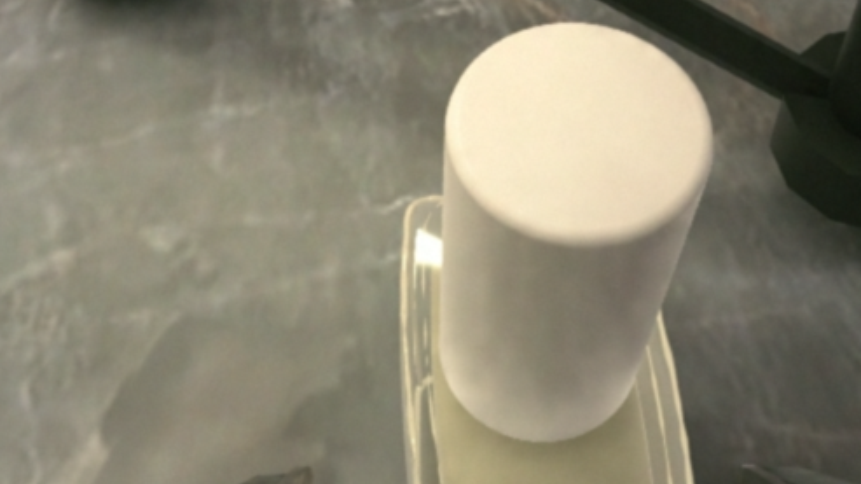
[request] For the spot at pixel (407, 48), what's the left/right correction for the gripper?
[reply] About 12 millimeters left.
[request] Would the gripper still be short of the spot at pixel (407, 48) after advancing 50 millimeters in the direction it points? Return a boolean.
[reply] True
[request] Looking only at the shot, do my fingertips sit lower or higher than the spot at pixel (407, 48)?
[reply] The fingertips are lower in the shot.
